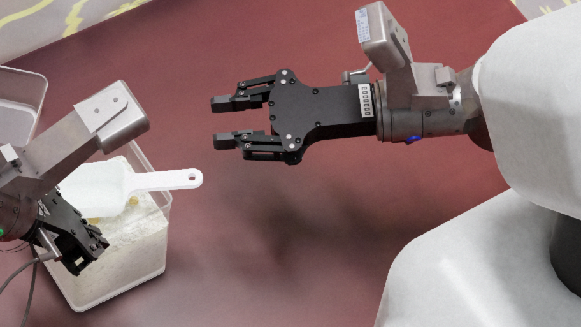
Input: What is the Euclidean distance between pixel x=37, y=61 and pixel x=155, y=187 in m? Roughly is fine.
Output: Approx. 0.3 meters
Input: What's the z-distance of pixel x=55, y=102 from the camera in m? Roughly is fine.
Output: Approx. 1.8 meters
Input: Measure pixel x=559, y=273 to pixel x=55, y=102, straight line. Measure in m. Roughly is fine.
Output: Approx. 0.8 meters
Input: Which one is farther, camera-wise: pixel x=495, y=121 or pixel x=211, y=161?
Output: Pixel x=211, y=161
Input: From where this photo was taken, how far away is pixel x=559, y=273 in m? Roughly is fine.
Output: Approx. 1.1 meters
